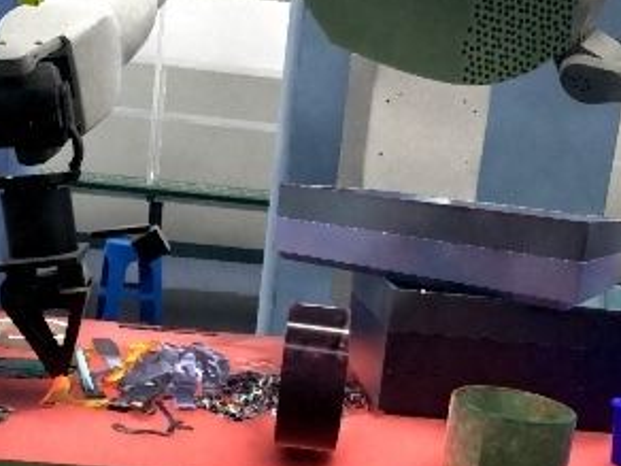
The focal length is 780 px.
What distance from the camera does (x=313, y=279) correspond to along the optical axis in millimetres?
2154

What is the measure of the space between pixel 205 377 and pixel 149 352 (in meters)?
0.11

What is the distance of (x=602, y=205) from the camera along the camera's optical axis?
2238 millimetres

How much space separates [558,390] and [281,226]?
0.32 metres

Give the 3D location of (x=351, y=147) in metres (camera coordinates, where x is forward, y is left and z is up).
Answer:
(1.252, -0.064, 0.132)

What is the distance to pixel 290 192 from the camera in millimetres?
820

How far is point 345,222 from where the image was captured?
2.589 ft

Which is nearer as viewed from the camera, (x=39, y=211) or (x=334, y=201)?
(x=39, y=211)

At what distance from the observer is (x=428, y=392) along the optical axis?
0.72 meters

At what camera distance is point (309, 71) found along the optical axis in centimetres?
209.7

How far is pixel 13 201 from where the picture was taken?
61.6 cm

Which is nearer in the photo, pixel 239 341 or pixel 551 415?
pixel 551 415

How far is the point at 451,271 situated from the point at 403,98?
1.647ft

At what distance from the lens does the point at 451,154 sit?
47.49 inches

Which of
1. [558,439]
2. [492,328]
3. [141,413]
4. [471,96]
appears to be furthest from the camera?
[471,96]

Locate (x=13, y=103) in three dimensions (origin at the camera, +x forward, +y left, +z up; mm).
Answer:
(605, 230, 101)

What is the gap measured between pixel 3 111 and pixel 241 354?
0.40 m
